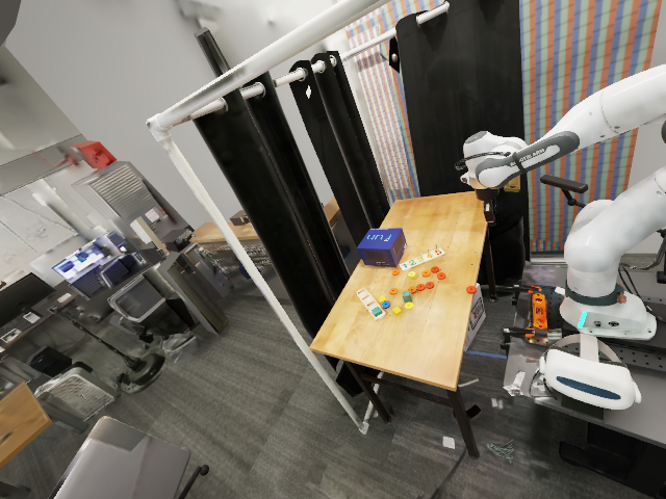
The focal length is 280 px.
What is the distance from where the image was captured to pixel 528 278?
1198mm

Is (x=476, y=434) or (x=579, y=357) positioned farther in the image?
(x=476, y=434)

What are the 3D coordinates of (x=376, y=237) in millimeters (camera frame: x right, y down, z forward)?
(225, -62, 1446)

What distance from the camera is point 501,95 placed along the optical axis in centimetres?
141.7

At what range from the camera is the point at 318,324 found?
1.490m

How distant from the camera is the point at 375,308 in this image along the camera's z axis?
1.200 m

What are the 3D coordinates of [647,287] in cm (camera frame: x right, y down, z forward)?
(111.1, 13.4, 98.1)

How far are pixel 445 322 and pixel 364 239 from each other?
600 mm

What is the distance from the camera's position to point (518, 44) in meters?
1.233

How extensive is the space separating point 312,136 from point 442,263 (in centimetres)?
93.6

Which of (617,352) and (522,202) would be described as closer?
(617,352)

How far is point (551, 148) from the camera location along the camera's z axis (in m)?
0.690

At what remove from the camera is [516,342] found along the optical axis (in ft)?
3.316

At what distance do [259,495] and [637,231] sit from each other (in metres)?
2.108

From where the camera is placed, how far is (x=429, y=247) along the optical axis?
1405mm

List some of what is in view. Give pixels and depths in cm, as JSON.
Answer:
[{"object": "wooden board", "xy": [365, 298], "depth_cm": 129.6}, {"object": "blue box", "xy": [386, 245], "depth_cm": 135.4}, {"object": "headset", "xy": [621, 394], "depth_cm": 65.0}, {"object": "numbered peg board", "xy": [406, 267], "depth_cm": 134.1}]

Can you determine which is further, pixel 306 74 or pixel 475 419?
pixel 475 419

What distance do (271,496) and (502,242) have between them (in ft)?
6.696
